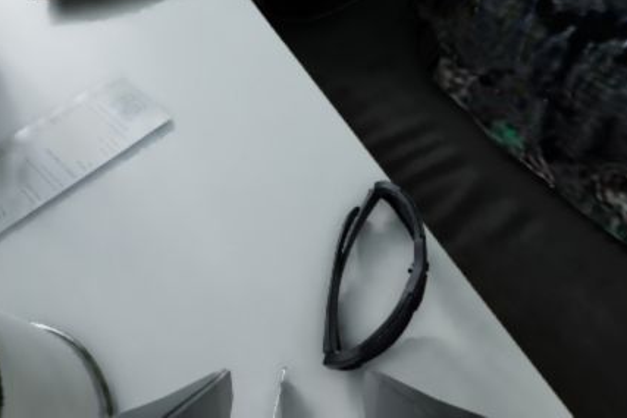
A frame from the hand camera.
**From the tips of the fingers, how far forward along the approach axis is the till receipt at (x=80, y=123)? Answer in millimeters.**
~270 mm

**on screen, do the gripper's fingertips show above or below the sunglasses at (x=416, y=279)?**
Below

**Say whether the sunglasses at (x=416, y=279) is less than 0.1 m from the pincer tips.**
No

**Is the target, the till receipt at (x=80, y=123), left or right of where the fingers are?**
Left

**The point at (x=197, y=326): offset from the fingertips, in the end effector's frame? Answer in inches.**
Left: 2.6 in, down: 4.1 in, forward: 4.9 in

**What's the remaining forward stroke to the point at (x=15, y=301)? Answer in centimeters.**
~13.7 cm

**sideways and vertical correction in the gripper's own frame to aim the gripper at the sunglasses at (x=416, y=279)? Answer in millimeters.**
Right: 71 mm, down: 59 mm

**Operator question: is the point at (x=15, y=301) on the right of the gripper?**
No

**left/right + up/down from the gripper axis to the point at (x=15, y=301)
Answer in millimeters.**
Left: 192 mm, down: 94 mm

